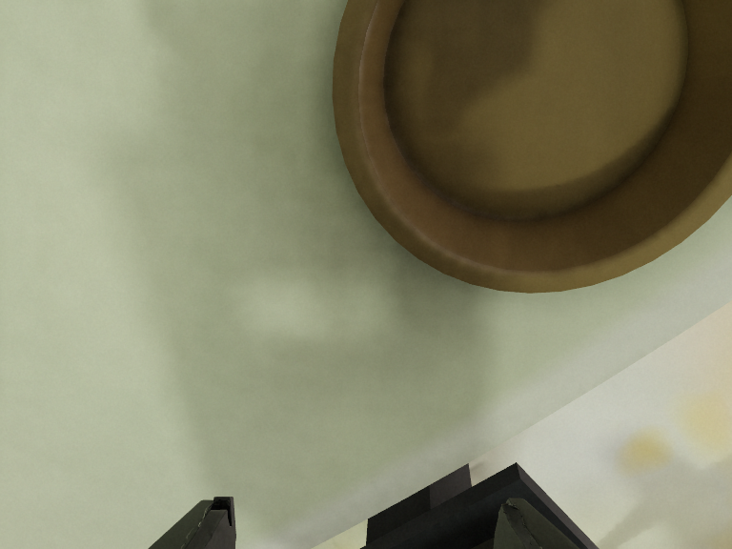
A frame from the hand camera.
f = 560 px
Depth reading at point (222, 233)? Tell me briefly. It's roughly 17.7 centimeters from the lens.
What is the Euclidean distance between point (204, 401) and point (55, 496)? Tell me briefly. roughly 8.6 centimeters
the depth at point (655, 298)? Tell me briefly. Point (655, 298) sits about 17.8 centimeters away.
